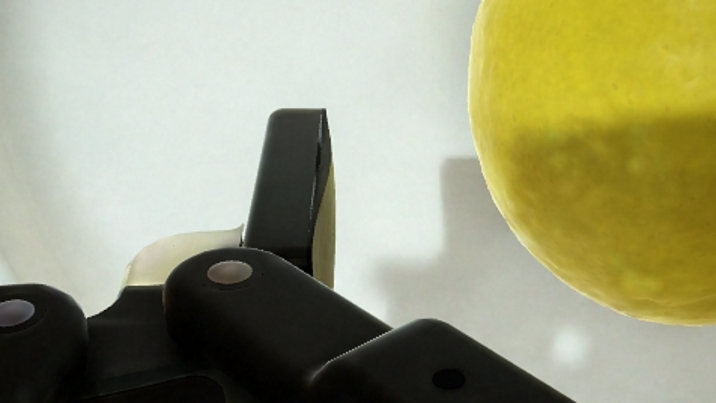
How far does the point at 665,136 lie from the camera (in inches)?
6.53

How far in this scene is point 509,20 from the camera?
182 mm

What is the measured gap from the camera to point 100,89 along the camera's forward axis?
0.223m

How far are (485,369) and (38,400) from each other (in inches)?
1.41

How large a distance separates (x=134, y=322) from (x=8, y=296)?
12mm

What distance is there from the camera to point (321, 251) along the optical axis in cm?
13.6

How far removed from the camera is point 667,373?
274mm

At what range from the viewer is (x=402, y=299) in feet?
0.837

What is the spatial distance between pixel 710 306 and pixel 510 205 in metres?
0.032

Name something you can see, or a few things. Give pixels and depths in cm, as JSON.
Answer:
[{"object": "yellow lemon", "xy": [710, 103], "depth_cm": 16.3}]

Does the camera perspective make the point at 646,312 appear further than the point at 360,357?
Yes

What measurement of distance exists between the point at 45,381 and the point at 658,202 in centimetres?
9.2

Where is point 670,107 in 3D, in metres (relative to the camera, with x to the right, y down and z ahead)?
(0.040, -0.012, 0.165)

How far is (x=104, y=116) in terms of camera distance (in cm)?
22.6

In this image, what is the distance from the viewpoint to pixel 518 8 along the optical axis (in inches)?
7.09

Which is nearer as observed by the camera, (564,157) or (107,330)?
(107,330)

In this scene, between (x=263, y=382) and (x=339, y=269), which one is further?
(x=339, y=269)

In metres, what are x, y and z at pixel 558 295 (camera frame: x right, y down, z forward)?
(0.040, 0.019, 0.259)
